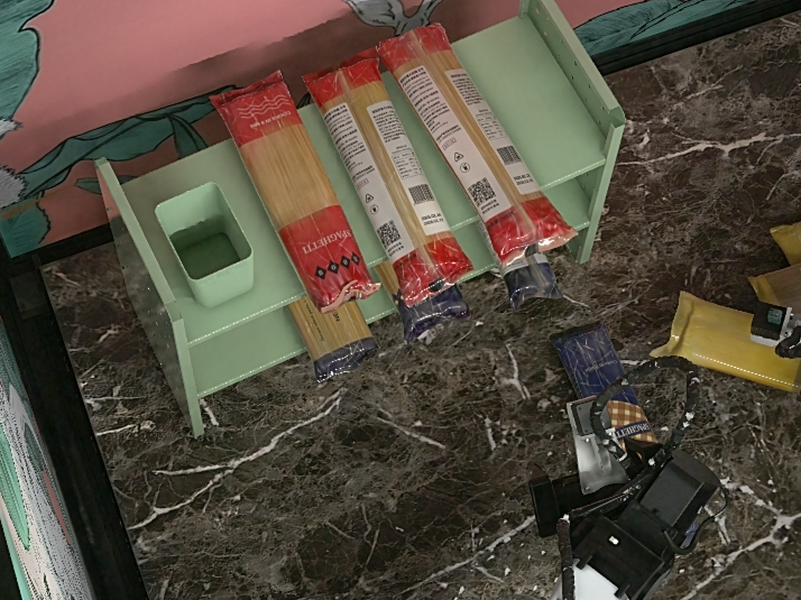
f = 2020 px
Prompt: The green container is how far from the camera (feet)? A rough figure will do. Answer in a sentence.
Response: The depth is 7 ft.

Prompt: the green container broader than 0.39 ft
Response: No.

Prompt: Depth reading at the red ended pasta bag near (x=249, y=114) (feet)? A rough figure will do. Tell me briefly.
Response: About 7 ft.

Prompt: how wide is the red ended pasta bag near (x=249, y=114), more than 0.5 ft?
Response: No.

